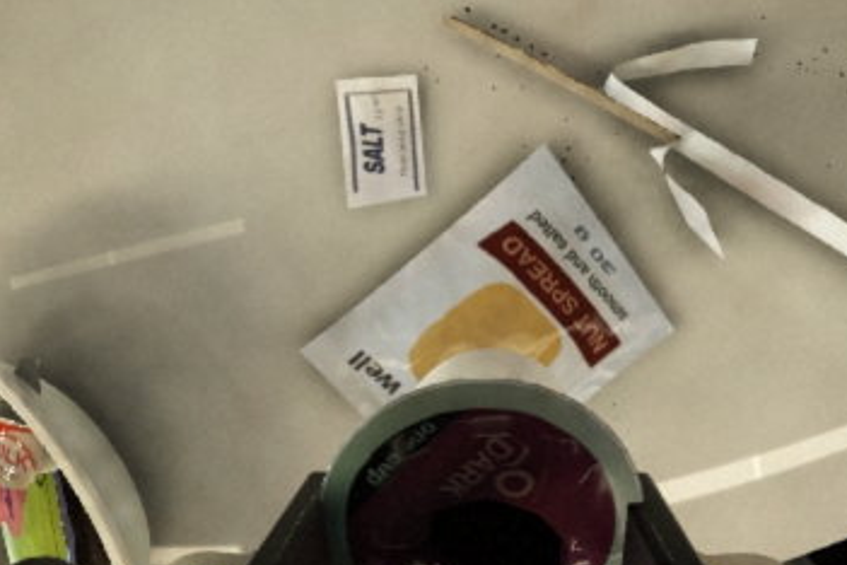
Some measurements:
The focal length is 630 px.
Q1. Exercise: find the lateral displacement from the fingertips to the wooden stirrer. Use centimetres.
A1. 0.3 to the left

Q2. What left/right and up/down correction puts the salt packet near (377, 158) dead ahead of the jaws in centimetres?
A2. 3.4 to the left, 7.2 up

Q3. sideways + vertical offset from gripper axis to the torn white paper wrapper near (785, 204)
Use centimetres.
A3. 8.8 to the right, 5.8 up

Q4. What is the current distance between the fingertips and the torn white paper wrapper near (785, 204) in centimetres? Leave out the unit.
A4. 12.7

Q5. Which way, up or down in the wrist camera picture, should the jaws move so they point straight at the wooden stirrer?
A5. up

